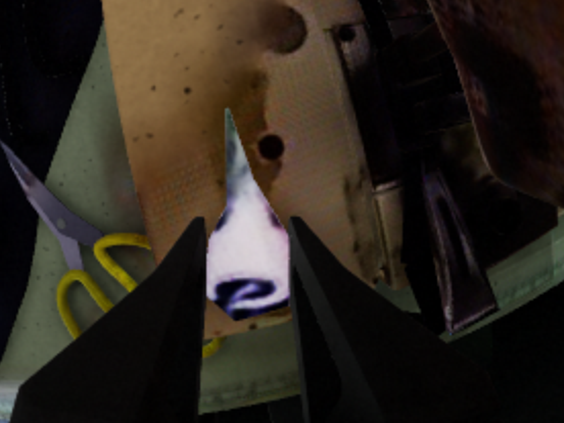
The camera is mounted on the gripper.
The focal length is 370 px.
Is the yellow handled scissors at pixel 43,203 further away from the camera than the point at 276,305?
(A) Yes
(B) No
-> A
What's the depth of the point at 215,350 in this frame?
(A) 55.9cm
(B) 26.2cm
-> B
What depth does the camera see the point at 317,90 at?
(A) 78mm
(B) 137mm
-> B
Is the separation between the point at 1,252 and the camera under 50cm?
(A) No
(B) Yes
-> B
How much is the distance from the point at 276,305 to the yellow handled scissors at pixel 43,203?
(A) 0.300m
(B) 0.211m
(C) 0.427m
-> B
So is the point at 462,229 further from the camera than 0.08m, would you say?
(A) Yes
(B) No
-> A
